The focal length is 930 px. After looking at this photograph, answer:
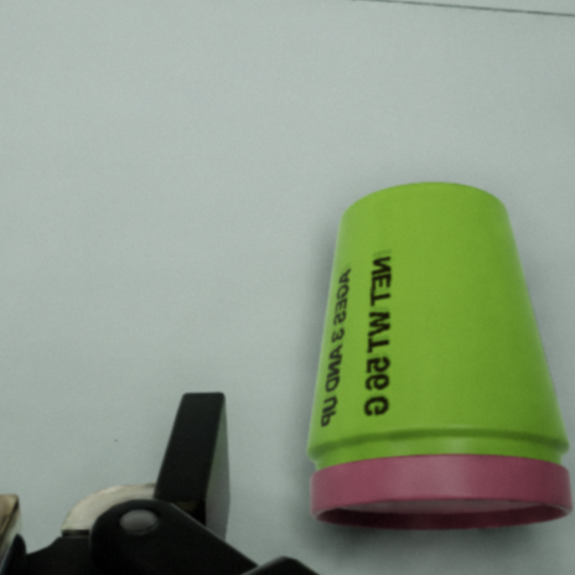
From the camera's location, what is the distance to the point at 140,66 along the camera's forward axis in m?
0.21

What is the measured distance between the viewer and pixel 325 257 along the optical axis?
203mm

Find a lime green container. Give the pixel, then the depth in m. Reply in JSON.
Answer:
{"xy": [419, 262], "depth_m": 0.165}

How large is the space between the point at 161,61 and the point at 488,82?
75 mm

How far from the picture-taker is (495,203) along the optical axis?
176 millimetres

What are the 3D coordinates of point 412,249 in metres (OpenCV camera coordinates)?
(0.022, -0.007, 0.166)

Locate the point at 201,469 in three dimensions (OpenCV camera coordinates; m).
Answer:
(-0.012, 0.025, 0.129)

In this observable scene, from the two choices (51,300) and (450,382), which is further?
(51,300)

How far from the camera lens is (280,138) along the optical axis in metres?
0.21

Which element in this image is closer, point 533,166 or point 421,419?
point 421,419

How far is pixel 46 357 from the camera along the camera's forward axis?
0.20 meters

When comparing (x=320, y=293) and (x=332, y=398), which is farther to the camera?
(x=320, y=293)

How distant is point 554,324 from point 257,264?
6.5cm

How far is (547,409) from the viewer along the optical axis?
0.16 m

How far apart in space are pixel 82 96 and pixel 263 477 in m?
0.09

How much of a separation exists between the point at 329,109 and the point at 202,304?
5.3 centimetres

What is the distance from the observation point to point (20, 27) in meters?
0.21

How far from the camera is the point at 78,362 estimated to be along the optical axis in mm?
198
